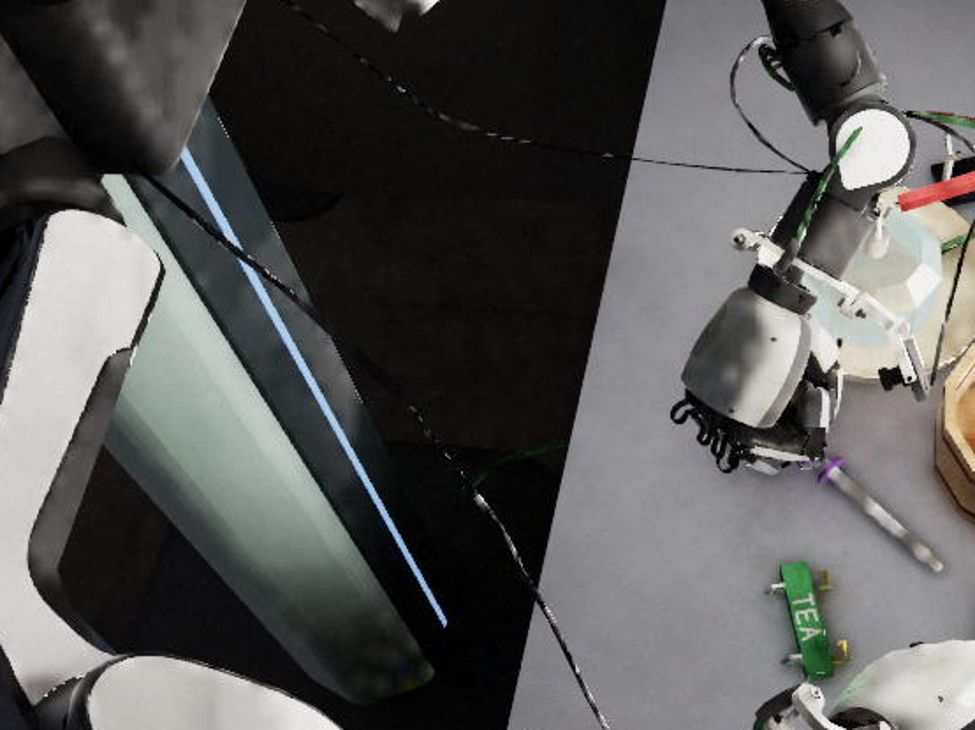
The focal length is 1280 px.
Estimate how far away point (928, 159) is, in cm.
115.6
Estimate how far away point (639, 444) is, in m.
1.02
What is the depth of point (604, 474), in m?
1.01
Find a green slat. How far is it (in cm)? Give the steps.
Location: (821, 664)
Opposite edges: (792, 563), (819, 678)
Size in the image = √((819 - 792)² + (678 - 563)²) = 118 px
Physical size ≈ 8.6 cm
Distance = focal length × physical size / size in the image = 1280 × 8.6 / 118 = 93.3 cm
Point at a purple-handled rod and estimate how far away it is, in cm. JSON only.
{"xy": [849, 488], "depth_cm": 96.9}
